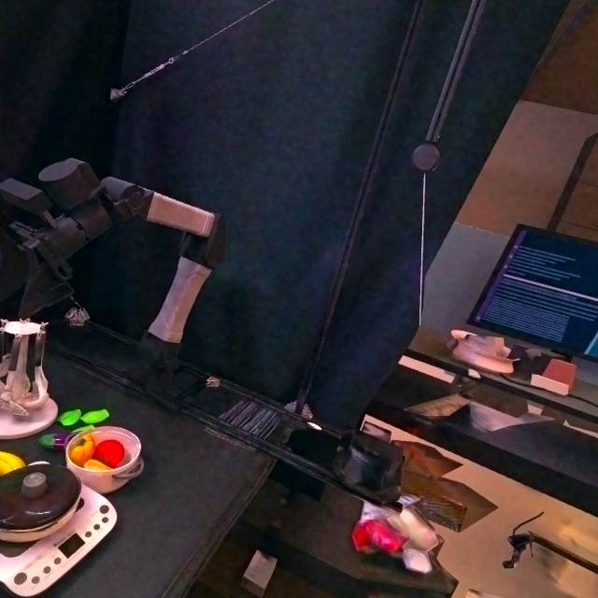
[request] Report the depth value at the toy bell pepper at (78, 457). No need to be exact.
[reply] 63cm
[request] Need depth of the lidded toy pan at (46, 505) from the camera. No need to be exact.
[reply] 51cm
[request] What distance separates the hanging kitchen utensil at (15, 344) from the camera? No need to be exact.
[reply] 67cm
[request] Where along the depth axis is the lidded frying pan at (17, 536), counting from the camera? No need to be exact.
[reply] 48cm
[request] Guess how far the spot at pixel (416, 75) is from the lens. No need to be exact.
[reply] 84cm
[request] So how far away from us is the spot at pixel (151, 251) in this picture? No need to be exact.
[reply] 109cm
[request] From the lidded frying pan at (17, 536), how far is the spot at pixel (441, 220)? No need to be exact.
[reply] 93cm
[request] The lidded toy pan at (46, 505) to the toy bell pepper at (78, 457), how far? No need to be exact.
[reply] 13cm
